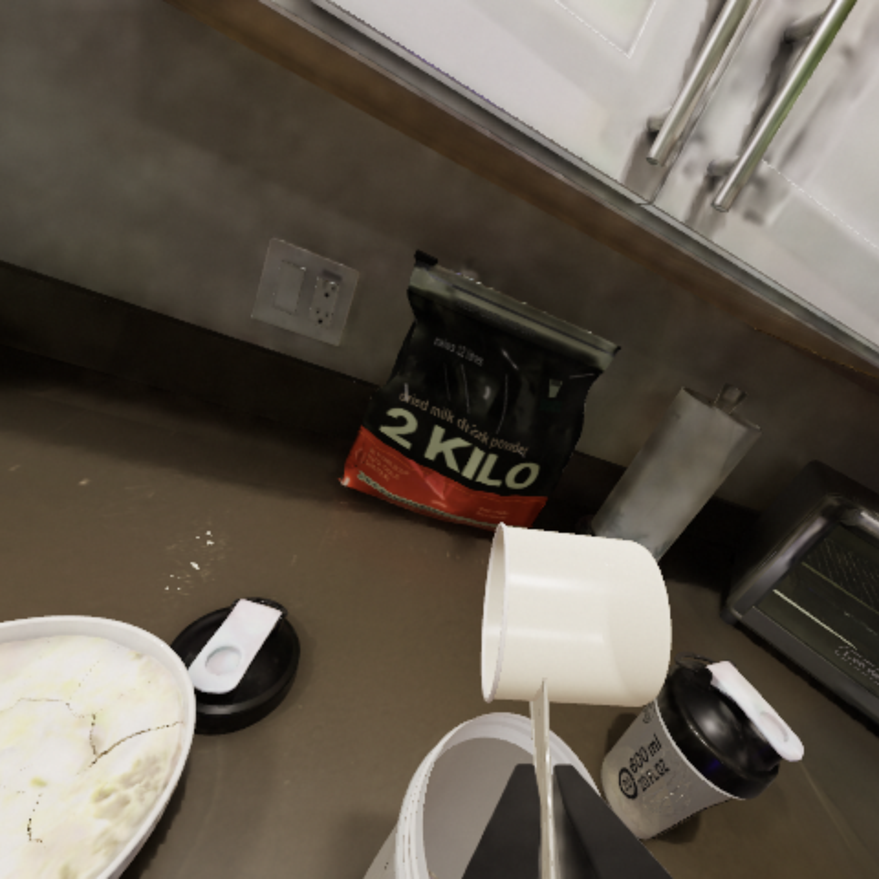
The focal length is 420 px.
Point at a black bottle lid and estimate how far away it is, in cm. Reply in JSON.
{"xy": [231, 660], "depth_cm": 30.2}
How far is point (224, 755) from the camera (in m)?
0.292
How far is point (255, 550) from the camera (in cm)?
43.9
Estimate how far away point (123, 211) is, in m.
0.501
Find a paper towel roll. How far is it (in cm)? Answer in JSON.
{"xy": [638, 513], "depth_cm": 65.4}
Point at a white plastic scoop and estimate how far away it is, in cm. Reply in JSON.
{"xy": [610, 647], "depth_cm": 10.1}
